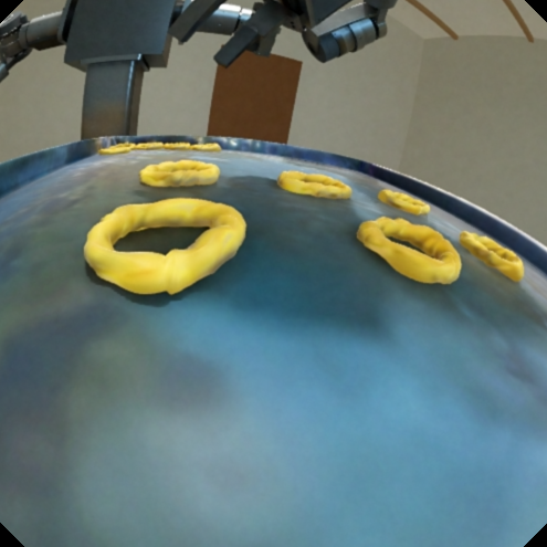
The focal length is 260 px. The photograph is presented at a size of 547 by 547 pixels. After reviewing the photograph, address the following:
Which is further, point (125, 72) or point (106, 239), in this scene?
point (125, 72)

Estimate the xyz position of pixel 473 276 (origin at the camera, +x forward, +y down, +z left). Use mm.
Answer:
(111, 2, -111)

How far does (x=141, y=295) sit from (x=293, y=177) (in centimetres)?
17.7

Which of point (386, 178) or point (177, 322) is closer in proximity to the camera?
point (177, 322)

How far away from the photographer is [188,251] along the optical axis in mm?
62

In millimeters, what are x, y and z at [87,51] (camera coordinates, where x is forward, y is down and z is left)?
(329, -540, 452)

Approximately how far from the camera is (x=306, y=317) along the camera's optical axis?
0.063 m

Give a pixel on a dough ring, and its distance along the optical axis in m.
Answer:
(101, 259), 0.056 m

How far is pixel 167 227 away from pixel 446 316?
0.111 metres

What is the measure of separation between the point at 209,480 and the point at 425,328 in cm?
6.8

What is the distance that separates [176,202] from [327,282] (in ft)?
0.210

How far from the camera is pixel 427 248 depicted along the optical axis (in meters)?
0.122

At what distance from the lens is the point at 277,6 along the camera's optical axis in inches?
5.07

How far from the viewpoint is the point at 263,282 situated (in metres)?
0.074

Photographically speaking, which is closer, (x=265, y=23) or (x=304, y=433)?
(x=304, y=433)

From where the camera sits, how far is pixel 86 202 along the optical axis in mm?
111

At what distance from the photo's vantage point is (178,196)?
136 millimetres

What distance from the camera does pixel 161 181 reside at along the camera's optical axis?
14.6 centimetres
